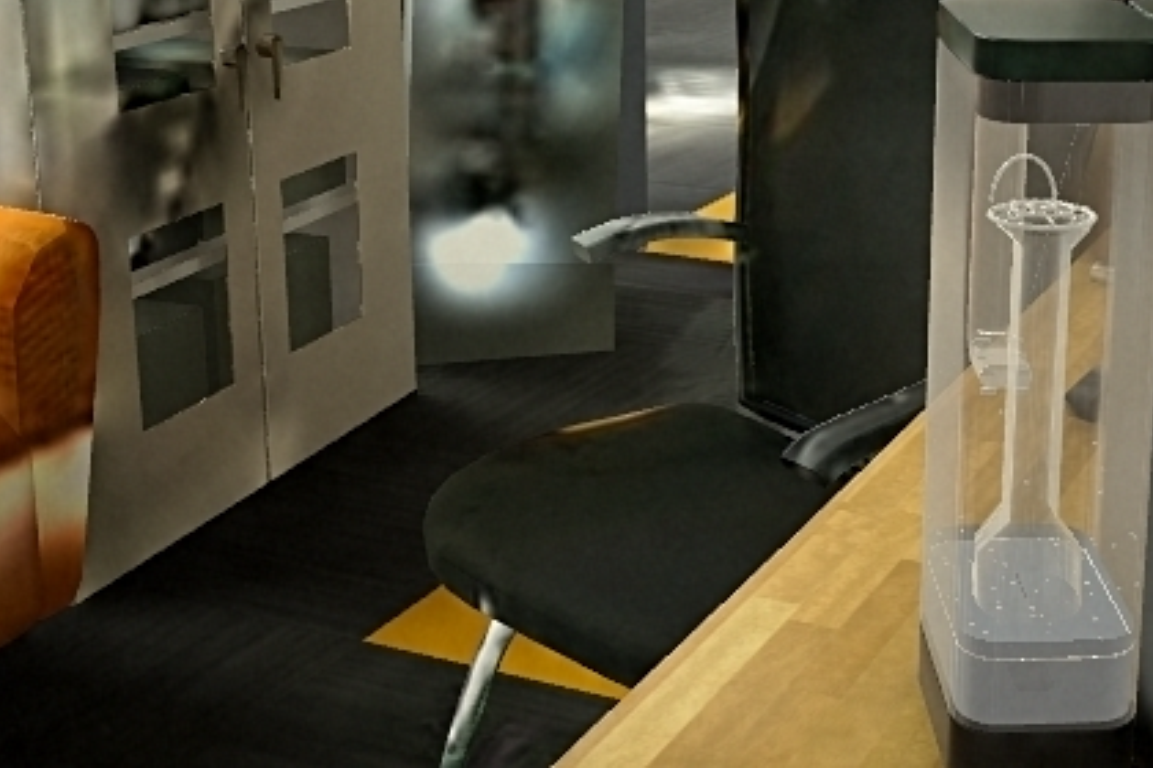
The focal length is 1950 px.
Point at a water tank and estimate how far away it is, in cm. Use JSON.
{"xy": [1066, 629], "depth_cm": 76.5}
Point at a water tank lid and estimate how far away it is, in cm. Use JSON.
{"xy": [1061, 45], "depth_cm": 70.6}
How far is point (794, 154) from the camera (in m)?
2.015
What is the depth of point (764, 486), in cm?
178.8
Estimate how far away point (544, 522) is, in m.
1.702
